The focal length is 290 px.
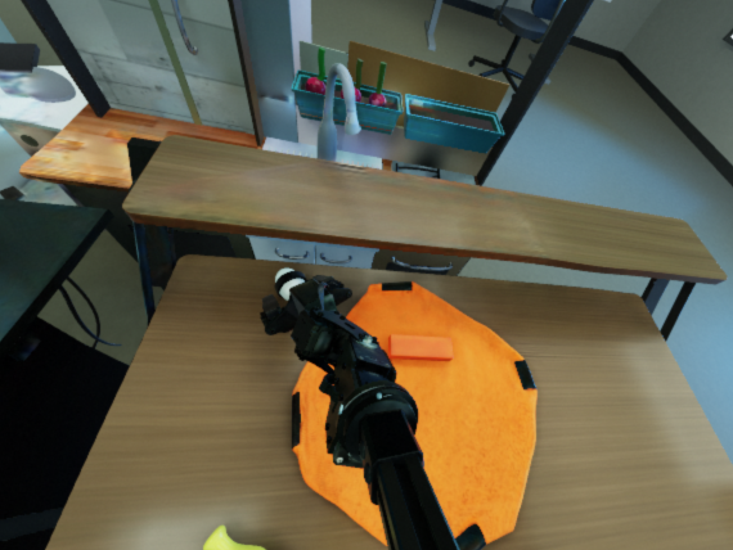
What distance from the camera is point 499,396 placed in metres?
0.36

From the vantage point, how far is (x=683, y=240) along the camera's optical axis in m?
0.40

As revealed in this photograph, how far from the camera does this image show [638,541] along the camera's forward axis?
0.29 meters

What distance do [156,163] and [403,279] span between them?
1.058ft

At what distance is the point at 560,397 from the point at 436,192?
338 mm

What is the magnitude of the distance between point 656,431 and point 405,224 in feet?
1.55

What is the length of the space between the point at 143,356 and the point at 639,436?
643 millimetres

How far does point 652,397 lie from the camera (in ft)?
1.26

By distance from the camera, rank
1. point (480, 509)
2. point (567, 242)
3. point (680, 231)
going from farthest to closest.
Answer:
1. point (680, 231)
2. point (567, 242)
3. point (480, 509)

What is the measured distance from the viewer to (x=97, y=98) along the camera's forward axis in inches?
29.61

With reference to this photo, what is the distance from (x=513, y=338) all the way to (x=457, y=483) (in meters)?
0.21

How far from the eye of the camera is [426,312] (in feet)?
1.36

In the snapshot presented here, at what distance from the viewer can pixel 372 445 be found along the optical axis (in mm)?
136

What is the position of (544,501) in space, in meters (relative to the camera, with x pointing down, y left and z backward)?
(0.265, -0.211, -0.304)

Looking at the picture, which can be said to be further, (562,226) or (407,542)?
(562,226)

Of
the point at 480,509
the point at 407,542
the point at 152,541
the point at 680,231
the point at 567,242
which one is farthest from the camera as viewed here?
the point at 680,231

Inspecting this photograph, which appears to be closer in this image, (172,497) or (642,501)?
(172,497)

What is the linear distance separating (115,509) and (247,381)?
13.7cm

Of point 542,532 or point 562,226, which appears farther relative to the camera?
point 562,226

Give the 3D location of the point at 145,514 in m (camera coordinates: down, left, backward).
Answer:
(0.213, 0.189, -0.279)

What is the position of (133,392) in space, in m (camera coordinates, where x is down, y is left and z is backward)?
(0.122, 0.234, -0.329)

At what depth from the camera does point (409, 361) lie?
37.3 cm

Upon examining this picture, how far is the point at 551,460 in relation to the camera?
32.7 centimetres
